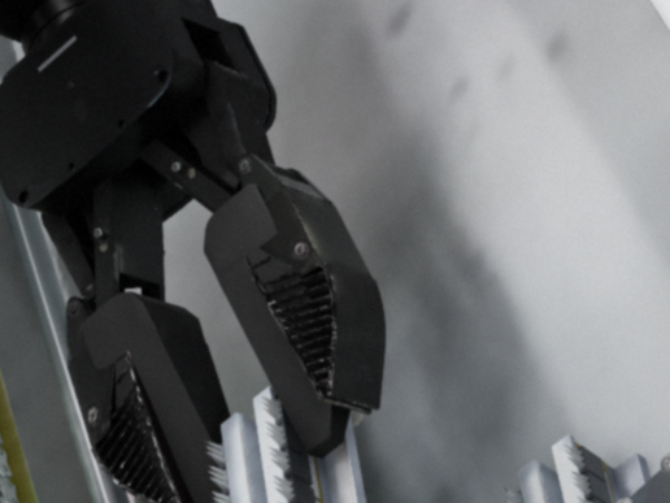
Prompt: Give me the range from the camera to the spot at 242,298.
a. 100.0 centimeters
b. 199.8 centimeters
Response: a. 100.0 centimeters

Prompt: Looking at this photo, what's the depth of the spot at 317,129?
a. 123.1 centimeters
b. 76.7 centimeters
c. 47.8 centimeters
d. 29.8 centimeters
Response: a. 123.1 centimeters

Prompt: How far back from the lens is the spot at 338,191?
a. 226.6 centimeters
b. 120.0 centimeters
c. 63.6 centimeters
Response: b. 120.0 centimeters

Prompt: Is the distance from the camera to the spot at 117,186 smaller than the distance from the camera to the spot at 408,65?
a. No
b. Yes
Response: b. Yes

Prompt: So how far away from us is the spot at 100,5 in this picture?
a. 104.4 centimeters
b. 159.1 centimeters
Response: a. 104.4 centimeters

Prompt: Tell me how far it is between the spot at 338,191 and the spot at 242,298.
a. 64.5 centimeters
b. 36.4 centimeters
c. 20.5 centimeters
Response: c. 20.5 centimeters

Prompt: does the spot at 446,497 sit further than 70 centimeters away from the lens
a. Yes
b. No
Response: a. Yes

